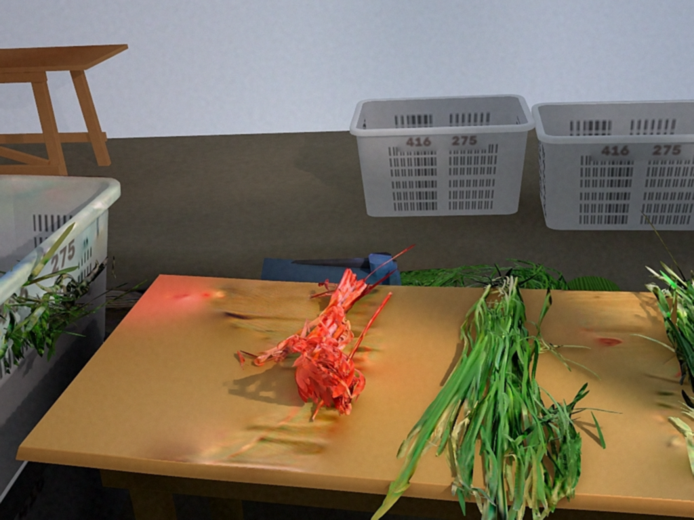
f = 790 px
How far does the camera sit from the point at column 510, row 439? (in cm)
88.3
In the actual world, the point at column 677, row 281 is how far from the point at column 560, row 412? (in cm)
36.1
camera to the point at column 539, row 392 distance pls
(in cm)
94.3
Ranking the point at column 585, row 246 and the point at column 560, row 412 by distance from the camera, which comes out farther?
point at column 585, row 246
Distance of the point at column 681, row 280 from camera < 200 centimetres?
yes
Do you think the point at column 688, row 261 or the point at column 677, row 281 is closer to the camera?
point at column 677, row 281
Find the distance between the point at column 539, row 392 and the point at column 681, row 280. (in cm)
33.3
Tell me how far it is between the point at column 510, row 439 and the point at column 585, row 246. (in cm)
196.9
